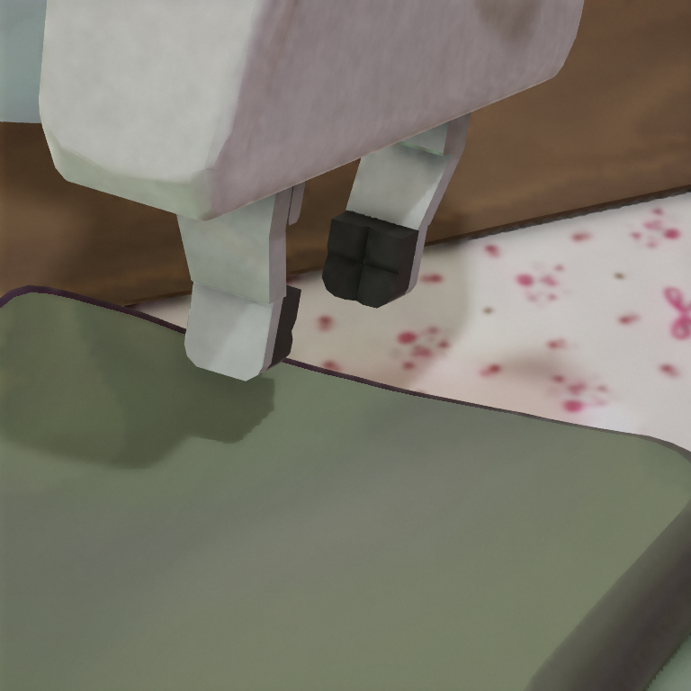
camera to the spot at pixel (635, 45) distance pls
86.7 cm
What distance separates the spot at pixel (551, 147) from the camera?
82.6 cm
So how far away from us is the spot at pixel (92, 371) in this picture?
59.4 cm
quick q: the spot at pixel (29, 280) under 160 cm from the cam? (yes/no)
yes
